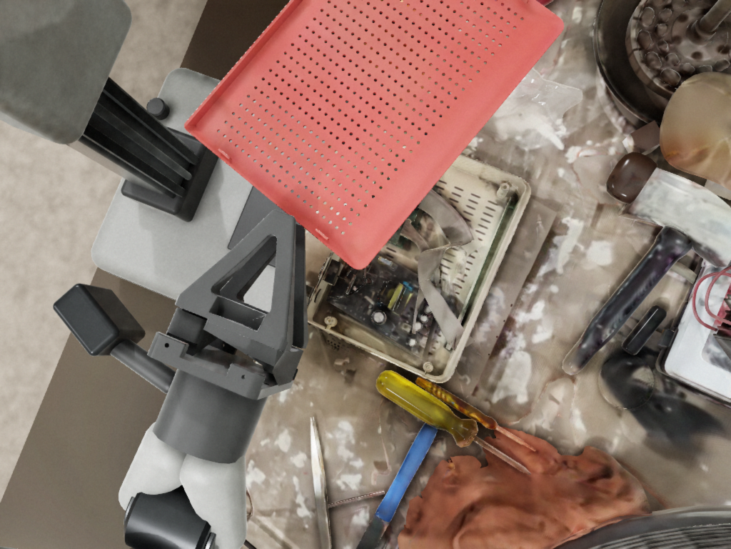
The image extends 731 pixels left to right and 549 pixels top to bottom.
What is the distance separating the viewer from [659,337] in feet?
1.932

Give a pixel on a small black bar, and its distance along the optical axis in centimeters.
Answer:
[639, 334], 57.6 centimeters

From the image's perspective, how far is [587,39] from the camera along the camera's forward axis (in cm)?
62.9

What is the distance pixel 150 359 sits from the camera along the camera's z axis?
37.2cm

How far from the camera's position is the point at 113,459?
141.3 cm

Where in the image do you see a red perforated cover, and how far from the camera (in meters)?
(338,111), 0.386 meters

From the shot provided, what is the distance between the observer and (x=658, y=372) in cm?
58.5

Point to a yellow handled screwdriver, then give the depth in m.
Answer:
(395,389), 0.578 m

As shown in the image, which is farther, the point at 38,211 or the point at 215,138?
the point at 38,211

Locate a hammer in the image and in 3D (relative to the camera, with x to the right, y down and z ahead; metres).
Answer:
(700, 231), at (0.293, -0.037, 0.535)

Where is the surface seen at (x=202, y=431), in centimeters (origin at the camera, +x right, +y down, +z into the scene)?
(-9.1, 8.7, 34.1)

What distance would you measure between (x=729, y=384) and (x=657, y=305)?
0.305 ft

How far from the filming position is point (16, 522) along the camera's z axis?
4.640ft

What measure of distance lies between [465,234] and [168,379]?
12.97 inches

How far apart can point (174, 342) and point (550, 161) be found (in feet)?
1.435

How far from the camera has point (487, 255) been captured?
1.885 ft

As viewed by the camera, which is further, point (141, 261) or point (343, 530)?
point (141, 261)

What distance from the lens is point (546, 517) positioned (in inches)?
21.34

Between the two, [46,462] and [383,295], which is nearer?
[383,295]

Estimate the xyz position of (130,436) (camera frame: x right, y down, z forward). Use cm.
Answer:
(-54.3, 37.4, 141.6)

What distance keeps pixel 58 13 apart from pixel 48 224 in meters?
1.070

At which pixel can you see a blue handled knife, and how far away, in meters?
(408, 464), 0.584 meters
